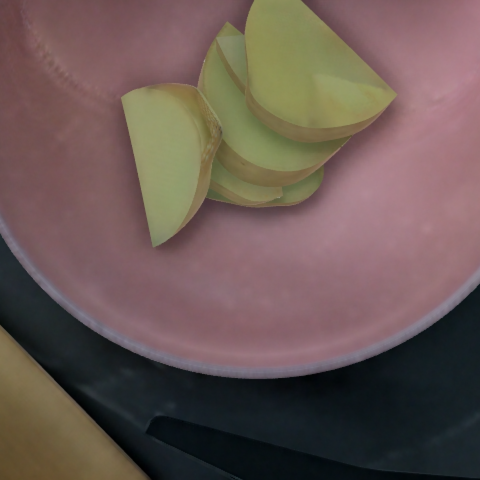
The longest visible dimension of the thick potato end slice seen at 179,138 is 4 centimeters.
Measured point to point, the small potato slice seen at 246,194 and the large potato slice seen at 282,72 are 4 centimeters apart.
